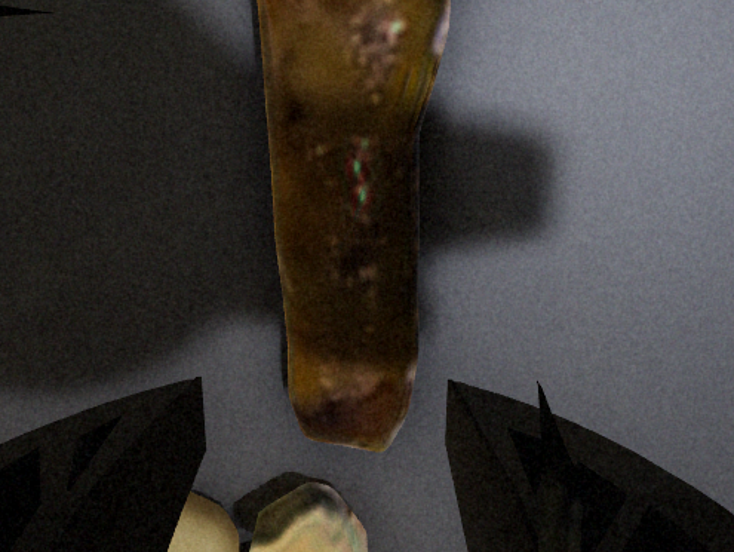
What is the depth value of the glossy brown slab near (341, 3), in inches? 5.6
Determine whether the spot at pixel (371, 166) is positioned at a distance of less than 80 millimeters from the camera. Nope
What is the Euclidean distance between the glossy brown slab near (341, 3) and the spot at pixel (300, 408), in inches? 2.7
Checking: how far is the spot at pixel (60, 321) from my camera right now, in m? 0.174
